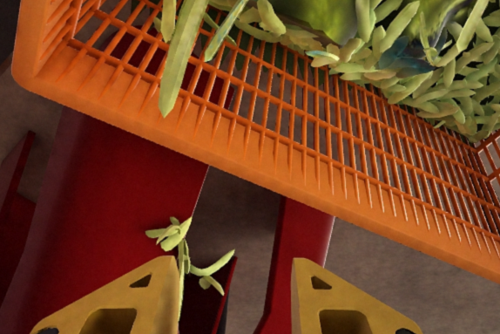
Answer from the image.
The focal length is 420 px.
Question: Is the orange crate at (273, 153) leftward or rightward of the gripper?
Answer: right

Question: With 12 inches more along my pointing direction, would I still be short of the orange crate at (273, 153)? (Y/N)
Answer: N

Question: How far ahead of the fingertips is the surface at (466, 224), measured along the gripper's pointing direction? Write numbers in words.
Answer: eight inches

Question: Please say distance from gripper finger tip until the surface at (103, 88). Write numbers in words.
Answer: nine inches

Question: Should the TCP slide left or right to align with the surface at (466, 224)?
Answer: right

